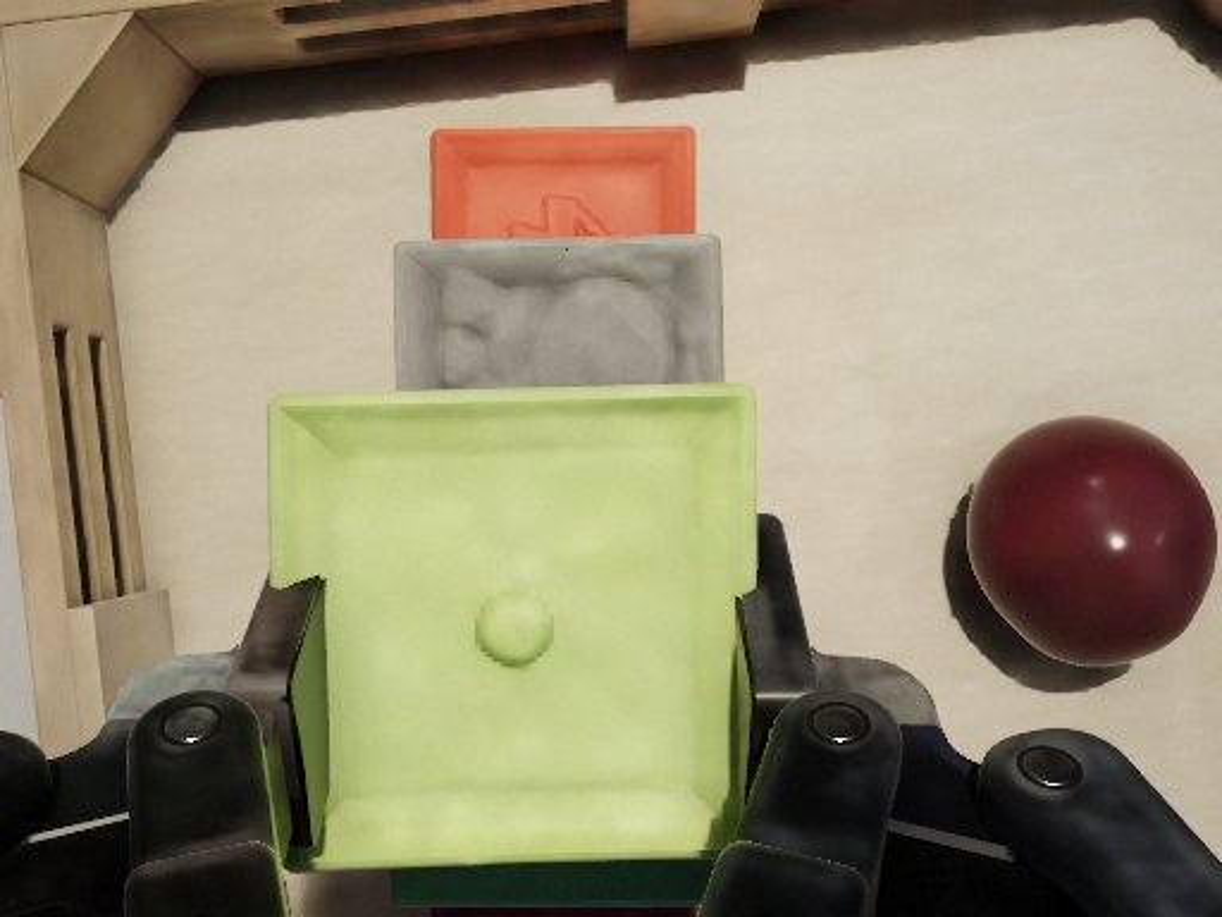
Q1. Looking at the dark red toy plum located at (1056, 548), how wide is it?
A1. Approximately 5.3 cm

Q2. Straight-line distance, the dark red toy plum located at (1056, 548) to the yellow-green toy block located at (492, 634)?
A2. Approximately 16.7 cm

